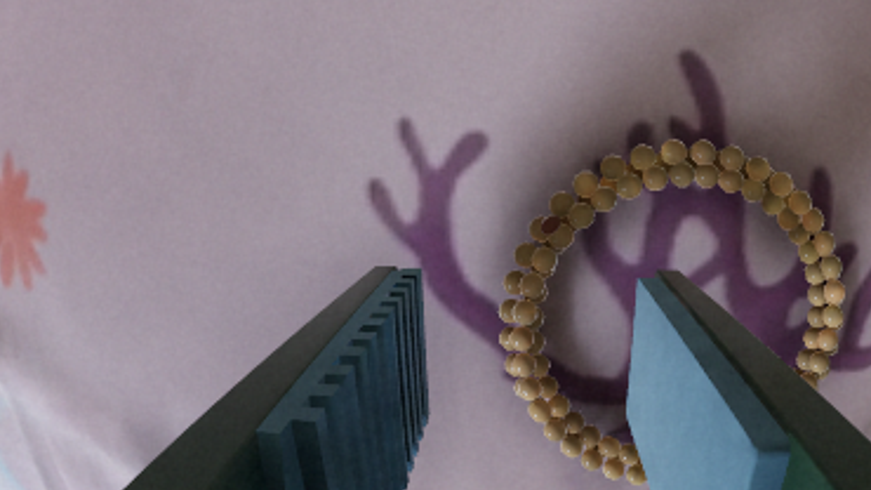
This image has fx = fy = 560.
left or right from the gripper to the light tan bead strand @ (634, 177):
right
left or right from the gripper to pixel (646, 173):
right
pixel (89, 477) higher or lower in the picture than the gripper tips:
lower
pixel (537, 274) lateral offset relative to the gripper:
right by 2 millimetres
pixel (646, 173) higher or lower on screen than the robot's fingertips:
higher
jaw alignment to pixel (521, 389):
left by 1 millimetre, down by 12 millimetres
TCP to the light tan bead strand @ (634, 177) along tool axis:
10 millimetres
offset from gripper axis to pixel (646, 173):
right by 19 millimetres; up by 25 millimetres
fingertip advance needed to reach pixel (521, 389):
10 millimetres
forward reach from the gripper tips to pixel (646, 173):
11 millimetres
